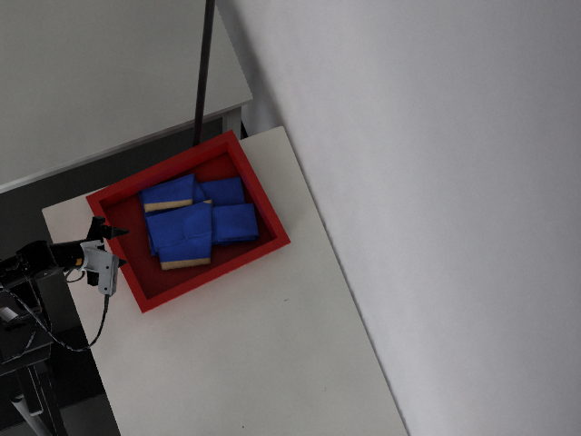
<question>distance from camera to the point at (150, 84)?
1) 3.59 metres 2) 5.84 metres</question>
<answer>1</answer>
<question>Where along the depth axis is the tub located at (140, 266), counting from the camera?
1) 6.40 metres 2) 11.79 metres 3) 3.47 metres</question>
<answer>3</answer>
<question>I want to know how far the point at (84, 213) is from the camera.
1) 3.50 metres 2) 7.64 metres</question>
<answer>1</answer>
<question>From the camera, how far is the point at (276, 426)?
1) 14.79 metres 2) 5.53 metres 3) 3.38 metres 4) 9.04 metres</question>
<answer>3</answer>
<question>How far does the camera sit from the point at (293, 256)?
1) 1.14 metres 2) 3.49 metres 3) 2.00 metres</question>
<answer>2</answer>
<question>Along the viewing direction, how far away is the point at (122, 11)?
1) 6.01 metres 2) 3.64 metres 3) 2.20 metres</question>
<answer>2</answer>
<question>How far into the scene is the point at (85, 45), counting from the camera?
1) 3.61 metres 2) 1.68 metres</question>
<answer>1</answer>
